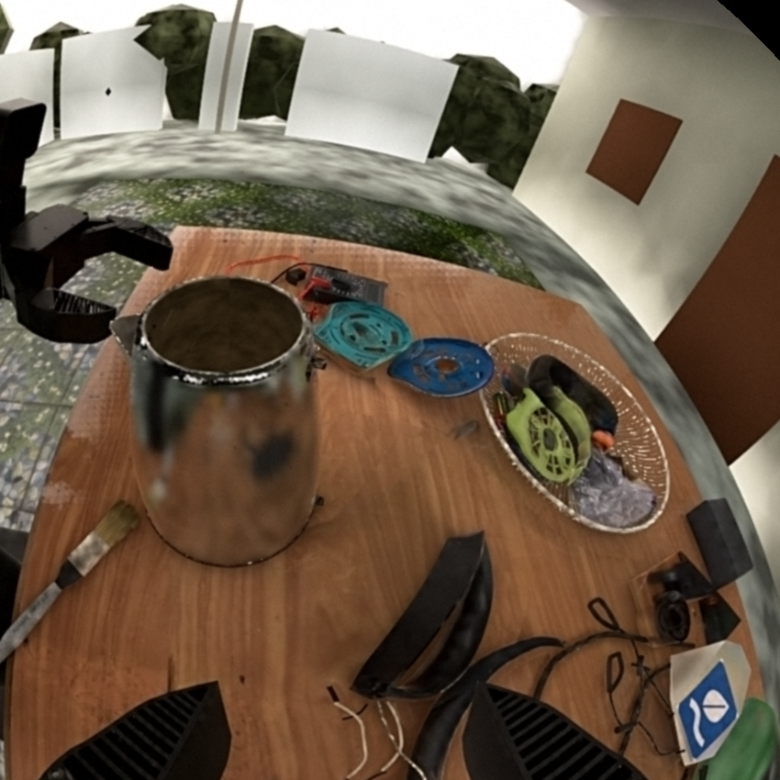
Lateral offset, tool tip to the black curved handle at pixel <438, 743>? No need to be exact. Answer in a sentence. The arm's lateral step to align the jaws with the black curved handle at pixel <438, 743> is 6 cm to the right.
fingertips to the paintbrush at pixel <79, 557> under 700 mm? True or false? true
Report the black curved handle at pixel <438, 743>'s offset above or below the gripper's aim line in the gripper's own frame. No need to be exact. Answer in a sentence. The TCP, moving up or down in the gripper frame to center on the black curved handle at pixel <438, 743>, needs to go 17 cm down.
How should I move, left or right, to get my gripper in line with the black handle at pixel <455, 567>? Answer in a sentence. With respect to the fingers, the black handle at pixel <455, 567> is located on the right.
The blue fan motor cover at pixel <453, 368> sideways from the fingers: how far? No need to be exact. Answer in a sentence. I need to move sideways to line up with the blue fan motor cover at pixel <453, 368>, and the move is 12 cm to the right.
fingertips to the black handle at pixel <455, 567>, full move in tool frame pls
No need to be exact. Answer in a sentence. The fingertips will meet the black handle at pixel <455, 567> after a gripper-frame move of 9 cm to the right, 7 cm down and 22 cm forward.
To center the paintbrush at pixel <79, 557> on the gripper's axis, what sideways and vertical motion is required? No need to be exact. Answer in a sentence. To line the gripper up with the paintbrush at pixel <79, 557> in its own frame, it should move 22 cm to the left and 5 cm down.
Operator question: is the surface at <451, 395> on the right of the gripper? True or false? true
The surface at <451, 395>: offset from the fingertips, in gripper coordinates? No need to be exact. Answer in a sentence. Using the gripper's own axes, the move from the fingertips to the surface at <451, 395> is 11 cm to the right, 7 cm up and 36 cm forward.
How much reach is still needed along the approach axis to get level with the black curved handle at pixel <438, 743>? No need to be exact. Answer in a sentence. The forward offset of the black curved handle at pixel <438, 743> from the gripper's fingertips along the gripper's pointing direction is 11 cm.
